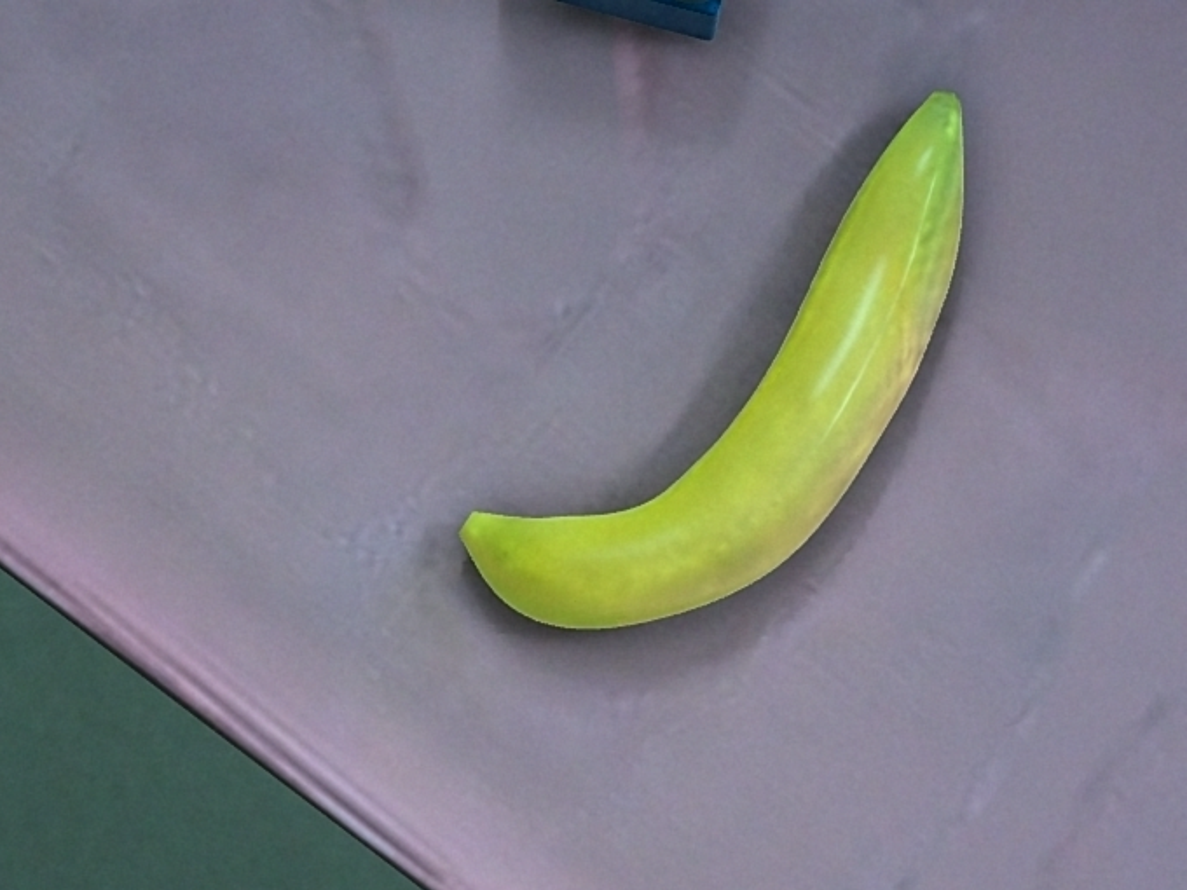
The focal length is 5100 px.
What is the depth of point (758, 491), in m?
1.423
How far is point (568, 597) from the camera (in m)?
1.428
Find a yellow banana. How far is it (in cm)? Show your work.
Location: (816, 419)
Edges: (536, 621), (959, 234)
Apparent size = sqrt((959 - 536)**2 + (621 - 234)**2) = 573 px
Real size ~ 16.3 cm
Depth = focal length * real size / apparent size = 5100 * 16.3 / 573 = 145.1 cm
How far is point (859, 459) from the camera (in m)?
1.435
